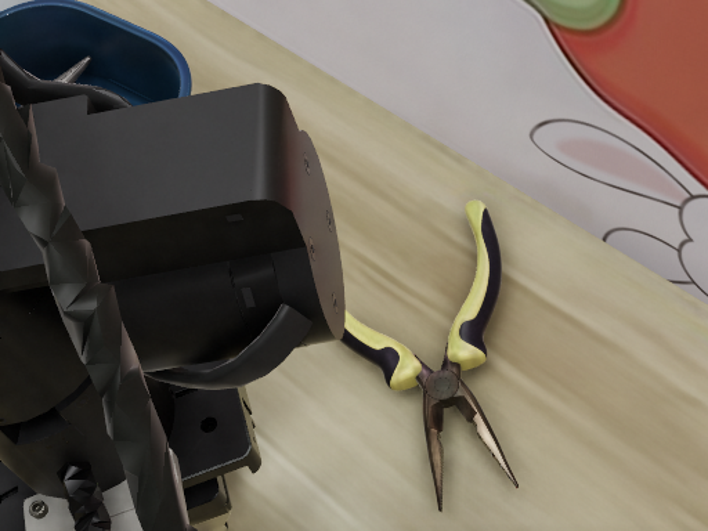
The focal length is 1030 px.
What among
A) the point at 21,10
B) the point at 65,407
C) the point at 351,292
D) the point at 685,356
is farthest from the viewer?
the point at 21,10

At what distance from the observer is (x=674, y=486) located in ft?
1.402

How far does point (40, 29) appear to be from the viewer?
599mm

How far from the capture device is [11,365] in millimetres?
270

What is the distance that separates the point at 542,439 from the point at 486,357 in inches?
1.75

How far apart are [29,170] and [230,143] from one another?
104 mm

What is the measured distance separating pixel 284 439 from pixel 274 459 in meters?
0.011

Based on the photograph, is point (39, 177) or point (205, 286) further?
point (205, 286)

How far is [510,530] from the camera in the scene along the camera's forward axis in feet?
1.419

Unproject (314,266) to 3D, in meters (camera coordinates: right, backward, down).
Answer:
(-0.010, -0.253, 0.000)

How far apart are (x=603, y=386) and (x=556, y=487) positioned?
0.051 meters

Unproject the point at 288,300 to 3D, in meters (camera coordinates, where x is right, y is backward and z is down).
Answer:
(-0.016, -0.252, 0.009)

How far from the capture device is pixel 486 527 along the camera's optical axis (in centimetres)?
43.5

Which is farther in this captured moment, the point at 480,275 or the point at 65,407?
the point at 480,275

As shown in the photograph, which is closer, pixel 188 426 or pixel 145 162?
pixel 145 162

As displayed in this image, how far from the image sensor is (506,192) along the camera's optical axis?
52.3 centimetres

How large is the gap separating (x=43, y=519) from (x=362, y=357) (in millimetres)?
190

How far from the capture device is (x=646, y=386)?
45.3cm

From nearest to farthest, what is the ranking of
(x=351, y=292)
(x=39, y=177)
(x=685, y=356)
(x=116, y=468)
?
(x=39, y=177), (x=116, y=468), (x=685, y=356), (x=351, y=292)

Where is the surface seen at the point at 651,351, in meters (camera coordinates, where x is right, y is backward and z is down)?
(0.133, -0.460, 0.039)

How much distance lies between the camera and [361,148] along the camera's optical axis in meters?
0.558

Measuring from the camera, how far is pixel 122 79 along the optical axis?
0.601 meters
